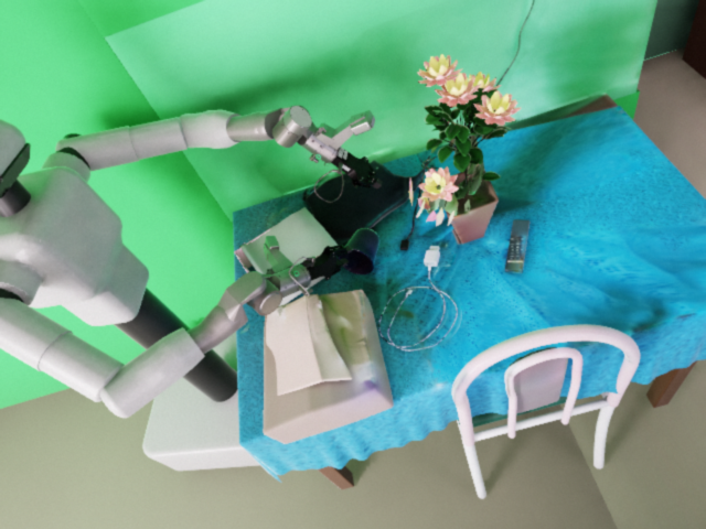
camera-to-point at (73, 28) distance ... 1.14 m
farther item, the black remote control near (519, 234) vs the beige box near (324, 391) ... the black remote control
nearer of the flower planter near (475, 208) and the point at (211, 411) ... the flower planter near (475, 208)
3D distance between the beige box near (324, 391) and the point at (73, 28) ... 1.01 m
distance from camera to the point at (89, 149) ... 1.20 m
